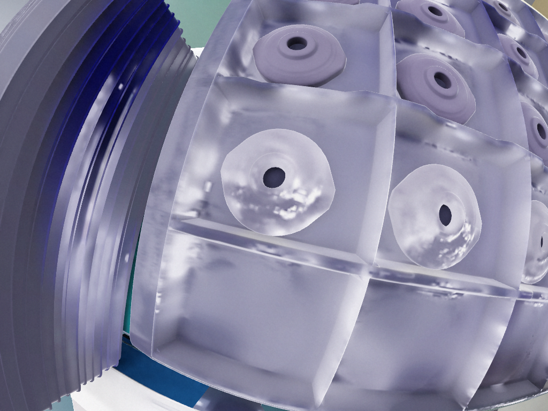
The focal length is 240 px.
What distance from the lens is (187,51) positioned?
0.830ft

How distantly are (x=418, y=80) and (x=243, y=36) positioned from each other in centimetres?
7.9

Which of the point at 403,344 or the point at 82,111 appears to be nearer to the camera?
the point at 403,344

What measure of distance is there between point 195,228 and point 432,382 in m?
0.12

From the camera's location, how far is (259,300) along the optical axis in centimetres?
8.5

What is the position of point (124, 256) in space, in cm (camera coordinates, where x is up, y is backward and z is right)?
(-5.7, -23.0, -16.9)

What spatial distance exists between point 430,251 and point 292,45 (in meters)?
0.10

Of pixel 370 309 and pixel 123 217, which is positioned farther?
pixel 123 217

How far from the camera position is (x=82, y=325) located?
16.3cm

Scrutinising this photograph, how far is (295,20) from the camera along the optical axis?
0.320 feet

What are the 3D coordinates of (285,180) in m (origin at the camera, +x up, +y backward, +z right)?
(0.009, -0.080, 0.004)

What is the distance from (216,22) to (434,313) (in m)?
0.48

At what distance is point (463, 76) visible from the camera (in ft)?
0.27

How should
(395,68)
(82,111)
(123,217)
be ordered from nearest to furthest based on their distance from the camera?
(395,68), (82,111), (123,217)

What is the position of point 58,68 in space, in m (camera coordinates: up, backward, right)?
(0.094, -0.097, -0.149)

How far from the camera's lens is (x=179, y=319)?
3.47 inches

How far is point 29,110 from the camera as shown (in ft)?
0.28

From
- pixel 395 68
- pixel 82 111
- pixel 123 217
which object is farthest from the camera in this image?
pixel 123 217

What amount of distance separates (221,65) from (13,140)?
0.14m

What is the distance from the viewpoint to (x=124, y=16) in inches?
5.28

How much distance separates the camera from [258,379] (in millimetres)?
75

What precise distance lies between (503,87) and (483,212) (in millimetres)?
67
